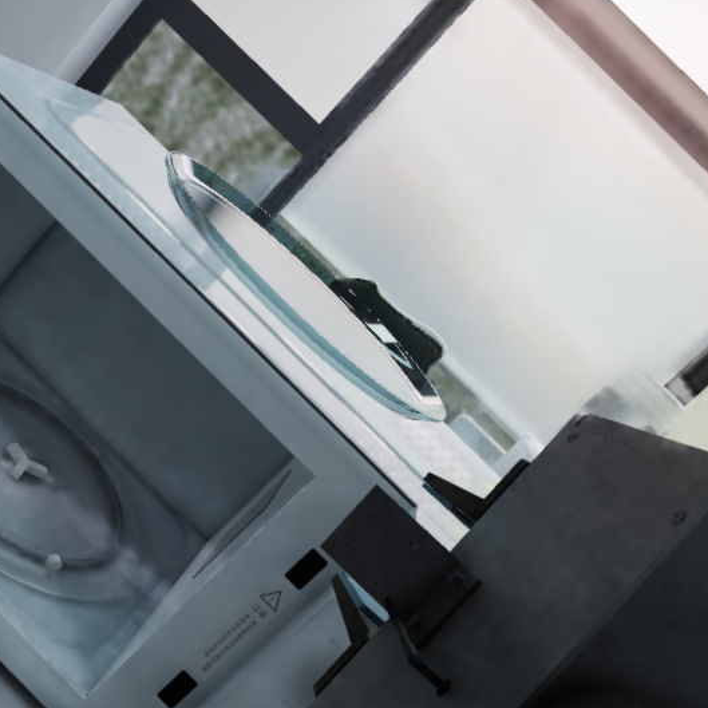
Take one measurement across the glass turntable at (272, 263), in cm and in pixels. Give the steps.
Physical size ≈ 23.2 cm
Endpoints: (166, 157), (430, 421)
Size in the image = √((430 - 166)² + (421 - 157)²) = 373 px
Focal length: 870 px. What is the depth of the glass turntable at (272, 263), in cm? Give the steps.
Distance = focal length · physical size / size in the image = 870 · 23.2 / 373 = 54.1 cm
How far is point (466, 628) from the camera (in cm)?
24.2
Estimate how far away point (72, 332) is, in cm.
74.0
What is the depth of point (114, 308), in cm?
73.0
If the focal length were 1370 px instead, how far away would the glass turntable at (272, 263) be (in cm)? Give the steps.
Distance = focal length · physical size / size in the image = 1370 · 23.2 / 373 = 85.2 cm
